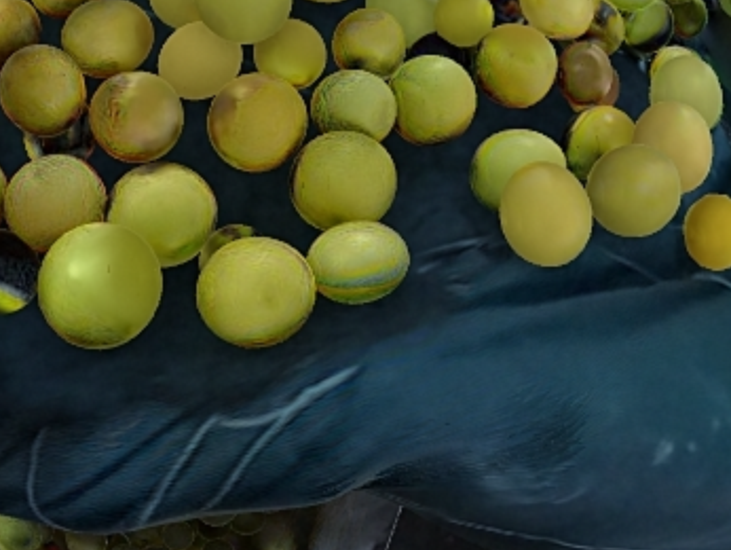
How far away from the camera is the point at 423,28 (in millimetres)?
233

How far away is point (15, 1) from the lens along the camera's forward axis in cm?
16.5

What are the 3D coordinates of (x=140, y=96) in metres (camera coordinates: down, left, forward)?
(-0.055, 0.069, 0.160)

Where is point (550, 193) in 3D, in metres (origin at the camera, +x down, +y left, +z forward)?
(-0.023, -0.057, 0.169)

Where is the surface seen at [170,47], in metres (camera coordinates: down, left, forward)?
(-0.079, 0.067, 0.180)

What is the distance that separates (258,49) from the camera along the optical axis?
0.193 metres

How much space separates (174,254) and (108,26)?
8.3cm

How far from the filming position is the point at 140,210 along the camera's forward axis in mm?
159

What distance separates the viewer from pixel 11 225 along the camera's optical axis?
0.154 meters

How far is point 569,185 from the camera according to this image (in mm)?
170

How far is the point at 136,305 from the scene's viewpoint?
0.145m

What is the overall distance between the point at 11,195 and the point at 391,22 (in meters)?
0.147

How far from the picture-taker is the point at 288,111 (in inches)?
6.89

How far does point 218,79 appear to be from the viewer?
0.187m

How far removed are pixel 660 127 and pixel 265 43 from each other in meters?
0.152
